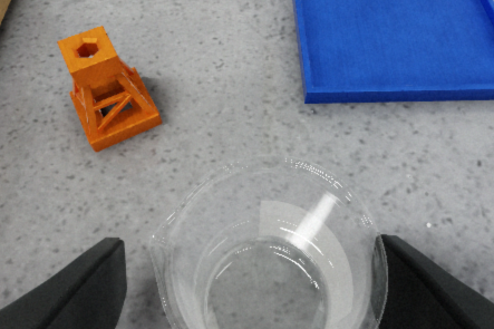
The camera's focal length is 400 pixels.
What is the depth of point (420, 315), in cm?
9.2
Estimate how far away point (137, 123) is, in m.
0.165
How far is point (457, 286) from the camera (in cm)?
9.0
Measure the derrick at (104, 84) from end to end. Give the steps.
Actual span ≈ 4.5 cm
Edges: (82, 32), (128, 138)
Span in pixels = √((128 - 82)² + (138 - 32)²) = 116 px
